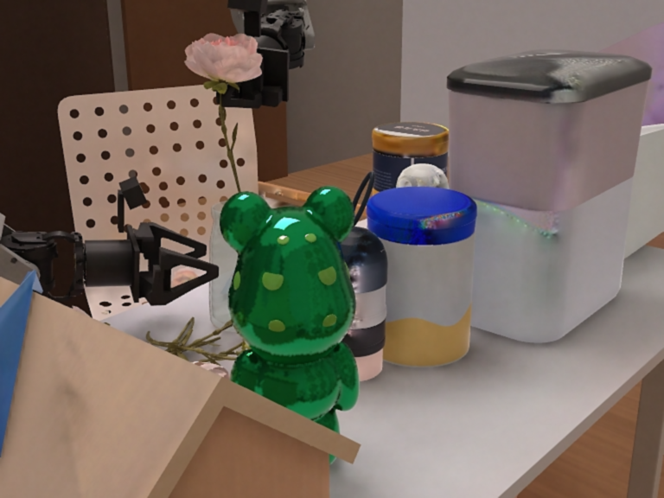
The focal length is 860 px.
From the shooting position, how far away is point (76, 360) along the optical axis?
519 mm

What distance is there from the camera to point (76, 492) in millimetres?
461

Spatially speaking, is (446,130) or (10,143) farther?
(10,143)

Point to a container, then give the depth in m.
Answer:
(572, 242), 1.035 m

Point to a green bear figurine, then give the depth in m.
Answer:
(303,347), 0.717 m

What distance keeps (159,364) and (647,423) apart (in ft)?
3.50

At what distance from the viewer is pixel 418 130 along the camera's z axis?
1.41 meters

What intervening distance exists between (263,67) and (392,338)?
368mm

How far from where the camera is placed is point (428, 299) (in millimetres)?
980

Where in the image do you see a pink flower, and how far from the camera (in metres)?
[226,56], 0.957 metres

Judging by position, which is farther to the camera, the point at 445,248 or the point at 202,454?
the point at 445,248

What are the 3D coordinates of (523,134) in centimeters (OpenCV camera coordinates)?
(21.9, -13.1, 98.3)

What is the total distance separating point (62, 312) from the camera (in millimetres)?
549

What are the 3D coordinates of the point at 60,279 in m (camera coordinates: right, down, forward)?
(-0.810, 0.091, 2.566)

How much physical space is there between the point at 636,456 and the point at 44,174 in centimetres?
177.4

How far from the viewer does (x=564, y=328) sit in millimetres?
1074

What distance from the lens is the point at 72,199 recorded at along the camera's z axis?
1.95m

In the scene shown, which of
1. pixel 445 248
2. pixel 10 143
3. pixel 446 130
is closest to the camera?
pixel 445 248

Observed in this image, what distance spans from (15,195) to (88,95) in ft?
1.95

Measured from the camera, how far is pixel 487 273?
107.2 centimetres
